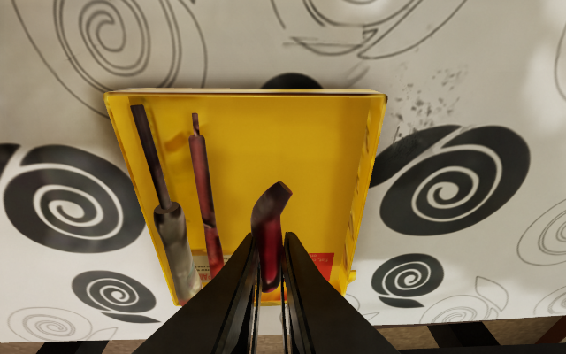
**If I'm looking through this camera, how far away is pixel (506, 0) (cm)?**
8.0 cm

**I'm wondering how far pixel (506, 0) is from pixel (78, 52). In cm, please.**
16.0 cm

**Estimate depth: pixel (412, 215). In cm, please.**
12.6 cm

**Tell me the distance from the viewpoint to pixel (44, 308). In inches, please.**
6.1 in

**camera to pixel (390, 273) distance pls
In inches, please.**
5.9 in

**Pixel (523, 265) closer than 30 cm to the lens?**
Yes

